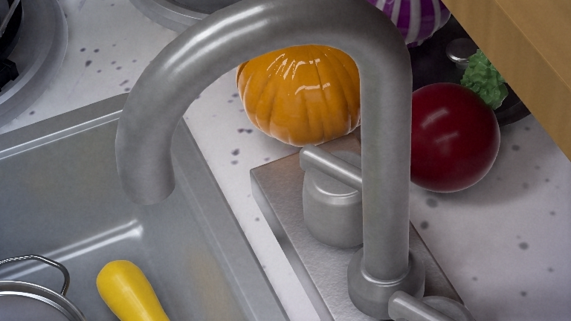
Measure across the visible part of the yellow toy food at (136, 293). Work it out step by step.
True size ≈ 2.1 cm
Opposite edges: (111, 310), (150, 284)
Apparent size = √((150 − 111)² + (310 − 284)²) = 47 px
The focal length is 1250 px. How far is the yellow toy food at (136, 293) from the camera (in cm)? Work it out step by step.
Depth = focal length × true size / apparent size = 1250 × 2.1 / 47 = 55.9 cm
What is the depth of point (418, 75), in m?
0.59
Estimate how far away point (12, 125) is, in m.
0.59
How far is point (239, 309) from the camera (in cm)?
51.0
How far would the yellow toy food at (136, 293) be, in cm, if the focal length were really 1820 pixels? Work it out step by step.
Depth = focal length × true size / apparent size = 1820 × 2.1 / 47 = 81.3 cm
